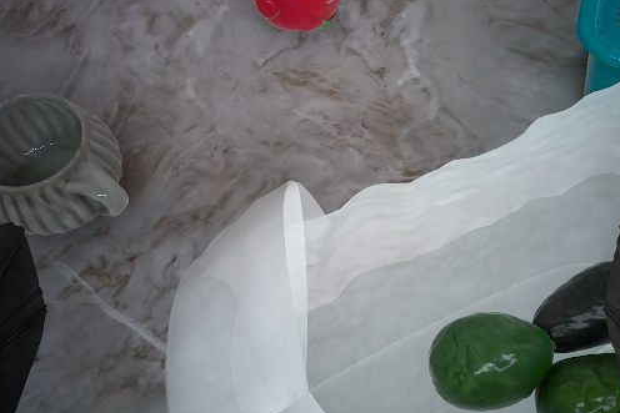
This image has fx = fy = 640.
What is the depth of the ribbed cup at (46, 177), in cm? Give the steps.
Real size ≈ 10.7 cm
Edge pixels: (34, 92), (55, 233)
Size in the image = √((55 - 34)² + (233 - 92)²) = 143 px
Depth = focal length × real size / size in the image = 640 × 10.7 / 143 = 47.9 cm
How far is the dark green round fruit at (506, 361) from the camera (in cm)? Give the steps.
Real size ≈ 8.2 cm
Edge pixels: (427, 361), (552, 361)
Size in the image = 552 - 427 = 125 px
Depth = focal length × real size / size in the image = 640 × 8.2 / 125 = 42.0 cm
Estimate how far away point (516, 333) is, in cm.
41.8
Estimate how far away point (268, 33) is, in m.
0.607
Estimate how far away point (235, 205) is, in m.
0.522
